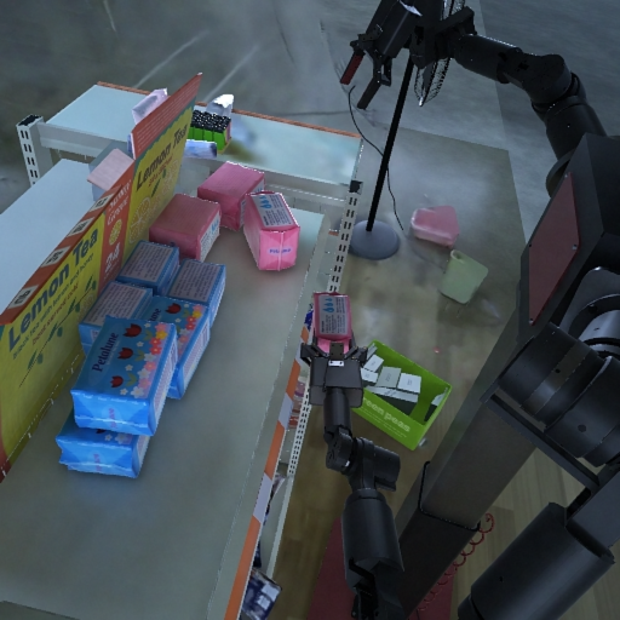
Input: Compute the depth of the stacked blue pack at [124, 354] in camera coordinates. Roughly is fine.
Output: 70 centimeters
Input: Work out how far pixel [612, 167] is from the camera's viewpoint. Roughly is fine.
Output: 83 centimeters
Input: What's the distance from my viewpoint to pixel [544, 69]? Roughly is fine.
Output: 108 centimeters
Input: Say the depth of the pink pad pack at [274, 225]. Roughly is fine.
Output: 104 centimeters
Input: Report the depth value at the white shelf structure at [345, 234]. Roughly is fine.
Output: 130 centimeters
